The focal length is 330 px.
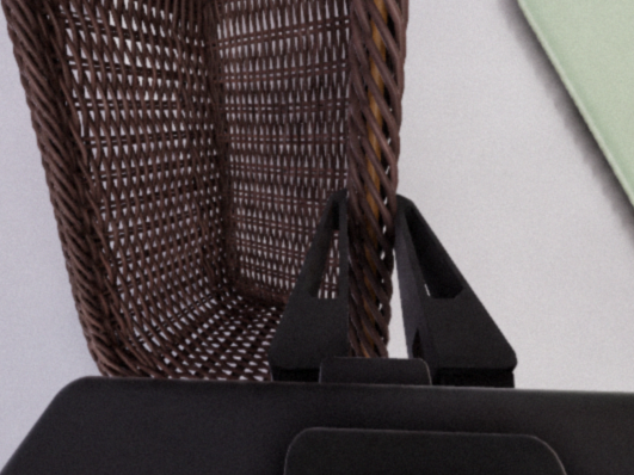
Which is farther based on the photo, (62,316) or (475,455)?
(62,316)

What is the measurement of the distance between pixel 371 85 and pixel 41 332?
29.2 cm

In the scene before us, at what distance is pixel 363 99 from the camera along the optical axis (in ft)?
0.313

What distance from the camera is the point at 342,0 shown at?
0.539 ft

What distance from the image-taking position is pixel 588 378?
23.8cm

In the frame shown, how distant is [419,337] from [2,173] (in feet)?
1.100

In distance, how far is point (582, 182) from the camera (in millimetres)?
194

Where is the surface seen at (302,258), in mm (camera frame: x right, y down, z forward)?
(-9, 13, 242)

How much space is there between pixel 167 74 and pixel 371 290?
19.7cm

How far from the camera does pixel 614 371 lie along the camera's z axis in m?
0.227

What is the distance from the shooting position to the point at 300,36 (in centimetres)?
18.3

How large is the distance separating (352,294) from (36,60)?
0.631 ft

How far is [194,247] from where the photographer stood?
0.263 meters

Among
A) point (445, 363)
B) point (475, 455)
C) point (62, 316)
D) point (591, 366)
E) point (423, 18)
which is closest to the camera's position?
point (475, 455)

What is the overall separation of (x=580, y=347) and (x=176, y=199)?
308mm

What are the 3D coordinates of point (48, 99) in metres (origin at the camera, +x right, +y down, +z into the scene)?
(-0.137, -0.073, 0.170)

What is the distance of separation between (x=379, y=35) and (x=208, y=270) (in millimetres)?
231

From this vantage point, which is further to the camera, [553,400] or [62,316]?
[62,316]

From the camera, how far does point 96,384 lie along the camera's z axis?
55 mm

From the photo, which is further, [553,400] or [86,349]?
[86,349]

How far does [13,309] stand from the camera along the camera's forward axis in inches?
9.91

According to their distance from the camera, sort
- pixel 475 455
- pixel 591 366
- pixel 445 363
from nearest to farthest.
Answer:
pixel 475 455 → pixel 445 363 → pixel 591 366

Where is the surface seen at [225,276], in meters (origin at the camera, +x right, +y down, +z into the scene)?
(-0.076, 0.030, 0.290)
